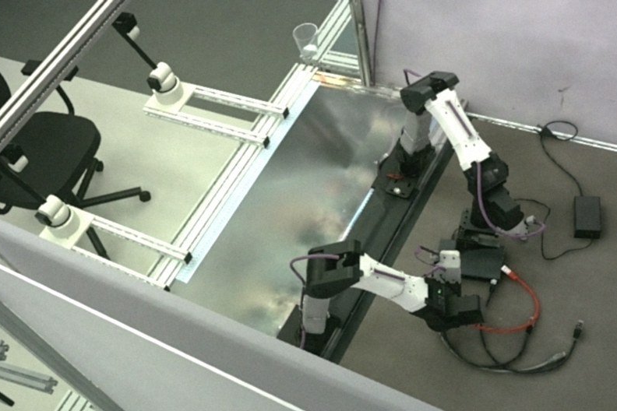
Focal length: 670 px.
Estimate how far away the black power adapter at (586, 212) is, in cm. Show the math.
Physical size: about 11.2 cm
Edges: (586, 196), (587, 238)
Size in the image = sqrt((587 - 586)^2 + (238 - 196)^2) = 42 px
Distance from the camera = focal length * physical size / size in the image = 670 * 11.2 / 42 = 178.7 cm
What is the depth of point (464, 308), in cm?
143.4
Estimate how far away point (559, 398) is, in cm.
150.5
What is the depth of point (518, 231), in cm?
159.1
